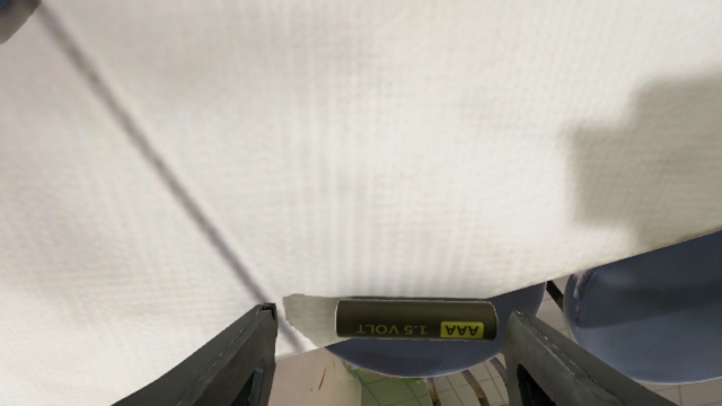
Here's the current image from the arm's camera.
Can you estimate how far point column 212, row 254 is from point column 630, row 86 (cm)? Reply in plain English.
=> Approximately 10.7 cm.
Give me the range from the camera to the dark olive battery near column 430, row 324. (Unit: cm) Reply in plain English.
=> Close to 9.4 cm.
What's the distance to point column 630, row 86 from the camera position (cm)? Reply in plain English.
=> It's roughly 7.4 cm from the lens.
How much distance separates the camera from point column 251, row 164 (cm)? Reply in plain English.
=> Its depth is about 8.6 cm.
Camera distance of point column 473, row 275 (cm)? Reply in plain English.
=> Looks like 9.9 cm.
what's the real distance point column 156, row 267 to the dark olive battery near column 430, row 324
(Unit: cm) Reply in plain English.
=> Estimated: 7.8 cm.
